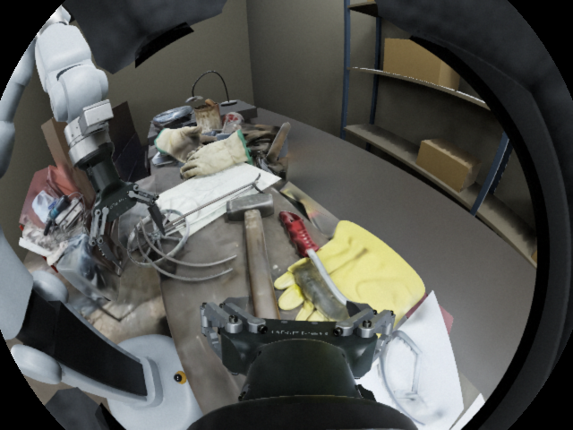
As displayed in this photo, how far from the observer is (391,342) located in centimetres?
23.3

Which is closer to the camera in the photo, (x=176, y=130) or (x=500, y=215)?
(x=176, y=130)

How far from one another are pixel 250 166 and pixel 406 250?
0.495 meters

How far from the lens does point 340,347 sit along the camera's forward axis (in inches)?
3.63

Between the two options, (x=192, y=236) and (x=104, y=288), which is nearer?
(x=192, y=236)

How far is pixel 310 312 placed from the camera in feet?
0.932

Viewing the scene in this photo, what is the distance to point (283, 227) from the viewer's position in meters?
0.434

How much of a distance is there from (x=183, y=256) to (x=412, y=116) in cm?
171.9

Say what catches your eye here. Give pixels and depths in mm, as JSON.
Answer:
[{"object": "hammer", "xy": [260, 297], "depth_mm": 289}, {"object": "metal wheel", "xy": [156, 238], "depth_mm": 394}, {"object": "white paper sheet", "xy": [438, 389], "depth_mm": 168}, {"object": "tan leather glove", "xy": [213, 159], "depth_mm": 587}]

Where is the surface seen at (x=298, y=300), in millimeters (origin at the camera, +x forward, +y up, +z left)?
(301, -128, -18)

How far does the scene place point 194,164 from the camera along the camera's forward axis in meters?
0.577

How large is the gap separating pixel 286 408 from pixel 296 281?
0.303m

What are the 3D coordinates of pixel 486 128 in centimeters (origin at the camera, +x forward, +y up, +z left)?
(80.1, 52.3, -121.2)

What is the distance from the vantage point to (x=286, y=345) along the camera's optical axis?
3.05 inches

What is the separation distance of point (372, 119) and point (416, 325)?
1.857 m

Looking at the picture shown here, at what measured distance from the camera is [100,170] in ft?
0.722

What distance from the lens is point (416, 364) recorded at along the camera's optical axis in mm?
202

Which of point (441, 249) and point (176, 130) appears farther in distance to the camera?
point (176, 130)
